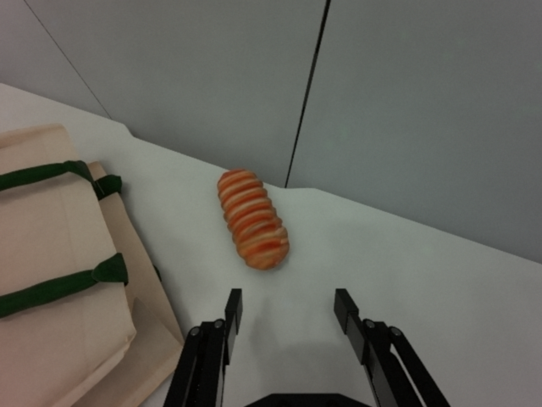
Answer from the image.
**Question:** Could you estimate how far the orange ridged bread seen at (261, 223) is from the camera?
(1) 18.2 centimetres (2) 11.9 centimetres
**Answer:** (1)

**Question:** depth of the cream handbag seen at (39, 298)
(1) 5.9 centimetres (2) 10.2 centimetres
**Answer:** (2)

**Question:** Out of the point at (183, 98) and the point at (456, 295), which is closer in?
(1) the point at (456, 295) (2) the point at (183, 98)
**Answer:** (1)

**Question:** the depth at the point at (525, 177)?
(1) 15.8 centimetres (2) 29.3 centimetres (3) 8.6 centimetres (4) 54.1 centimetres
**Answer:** (1)

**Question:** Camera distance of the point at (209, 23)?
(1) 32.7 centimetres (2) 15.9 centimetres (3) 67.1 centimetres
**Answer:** (2)

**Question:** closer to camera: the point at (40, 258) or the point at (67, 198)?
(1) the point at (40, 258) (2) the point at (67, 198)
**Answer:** (1)

